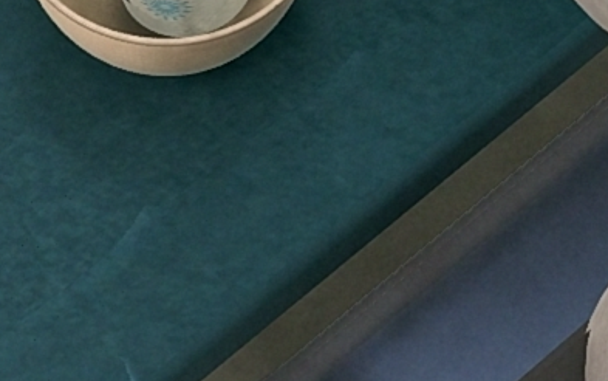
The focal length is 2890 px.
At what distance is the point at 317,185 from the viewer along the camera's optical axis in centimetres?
111.3

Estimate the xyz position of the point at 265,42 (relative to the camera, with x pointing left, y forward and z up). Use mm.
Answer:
(15, 1147, 59)

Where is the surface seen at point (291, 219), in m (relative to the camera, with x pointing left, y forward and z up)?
(0.005, 1.104, -0.011)

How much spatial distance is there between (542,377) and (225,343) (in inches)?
4.80

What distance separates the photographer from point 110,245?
109.6 cm

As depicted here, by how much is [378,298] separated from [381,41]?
377 millimetres

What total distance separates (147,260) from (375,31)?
0.454 feet

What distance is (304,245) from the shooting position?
1099 millimetres

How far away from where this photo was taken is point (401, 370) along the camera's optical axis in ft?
4.84

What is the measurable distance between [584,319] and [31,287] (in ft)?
1.57

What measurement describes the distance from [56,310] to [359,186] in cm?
12.7

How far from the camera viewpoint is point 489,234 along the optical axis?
152.1 cm

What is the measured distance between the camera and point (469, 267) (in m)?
1.51

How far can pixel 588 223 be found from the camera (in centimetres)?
152.4

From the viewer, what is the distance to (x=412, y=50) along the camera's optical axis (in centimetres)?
114.7

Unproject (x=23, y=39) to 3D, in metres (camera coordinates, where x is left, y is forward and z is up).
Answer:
(0.111, 1.143, 0.060)

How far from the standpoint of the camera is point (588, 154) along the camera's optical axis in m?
1.55

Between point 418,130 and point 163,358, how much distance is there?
0.14m
